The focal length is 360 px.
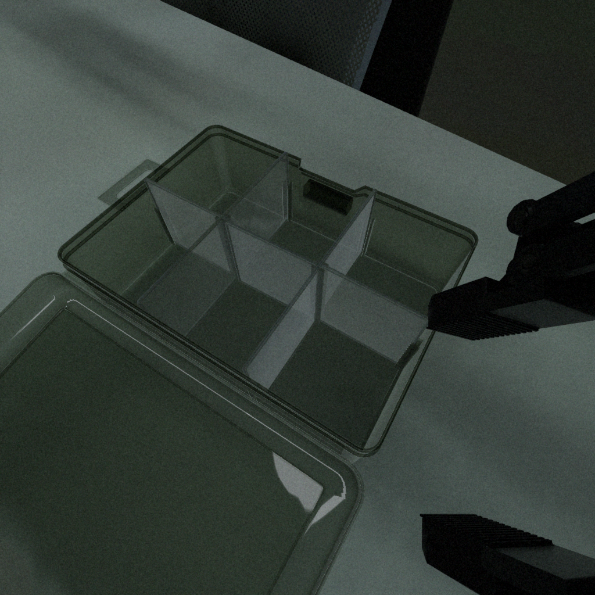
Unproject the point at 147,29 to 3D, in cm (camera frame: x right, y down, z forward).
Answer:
(-14.9, -26.8, 36.3)

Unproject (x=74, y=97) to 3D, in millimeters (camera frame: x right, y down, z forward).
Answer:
(-185, -166, 303)

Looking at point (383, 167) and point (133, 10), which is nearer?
point (383, 167)

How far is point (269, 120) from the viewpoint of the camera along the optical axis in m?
0.287

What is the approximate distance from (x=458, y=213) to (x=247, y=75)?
0.726 feet

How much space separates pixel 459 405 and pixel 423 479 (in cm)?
3.9

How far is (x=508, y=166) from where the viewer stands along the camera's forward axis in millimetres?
260

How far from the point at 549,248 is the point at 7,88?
0.415 meters

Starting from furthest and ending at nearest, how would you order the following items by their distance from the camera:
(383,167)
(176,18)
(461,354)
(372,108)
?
(176,18) > (372,108) > (383,167) > (461,354)

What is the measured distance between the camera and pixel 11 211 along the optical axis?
23.6 centimetres

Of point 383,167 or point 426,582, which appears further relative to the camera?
point 383,167

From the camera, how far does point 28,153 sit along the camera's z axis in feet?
0.873

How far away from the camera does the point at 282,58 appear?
1.101ft

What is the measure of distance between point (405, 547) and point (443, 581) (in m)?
0.017

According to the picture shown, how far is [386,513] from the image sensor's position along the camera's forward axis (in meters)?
0.150

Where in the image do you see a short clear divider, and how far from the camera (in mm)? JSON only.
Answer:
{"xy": [274, 275], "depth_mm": 181}

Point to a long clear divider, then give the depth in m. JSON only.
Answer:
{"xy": [289, 325], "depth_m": 0.155}

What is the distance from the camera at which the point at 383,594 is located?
0.137 meters

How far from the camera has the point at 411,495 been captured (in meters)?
0.154
